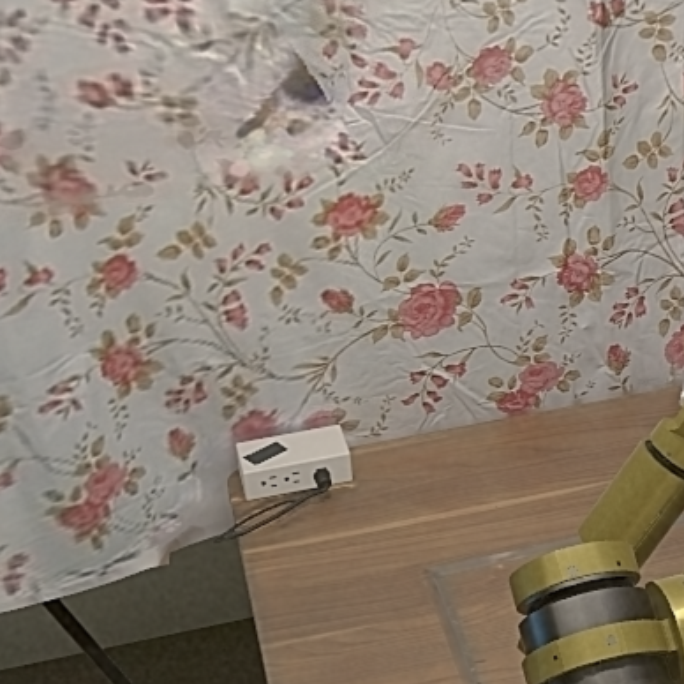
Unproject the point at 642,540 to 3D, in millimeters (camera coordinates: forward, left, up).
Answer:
(1467, -264, -174)

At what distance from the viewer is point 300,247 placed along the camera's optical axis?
2043mm

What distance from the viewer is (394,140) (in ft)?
6.550

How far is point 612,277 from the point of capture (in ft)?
7.134

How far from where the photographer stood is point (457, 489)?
2140 millimetres

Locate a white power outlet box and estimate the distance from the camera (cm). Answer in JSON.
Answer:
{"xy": [267, 476], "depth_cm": 213.6}

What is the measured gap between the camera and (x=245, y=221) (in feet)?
6.589

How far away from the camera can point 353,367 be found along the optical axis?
215.9 centimetres

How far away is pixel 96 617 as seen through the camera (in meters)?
3.184

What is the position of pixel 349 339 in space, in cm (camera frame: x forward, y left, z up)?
(213.2, -1.0, 0.4)

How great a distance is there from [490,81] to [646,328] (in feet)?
1.459

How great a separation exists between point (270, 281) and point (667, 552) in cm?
58.3

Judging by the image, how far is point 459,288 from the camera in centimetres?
213.0

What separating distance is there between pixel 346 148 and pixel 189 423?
425 mm
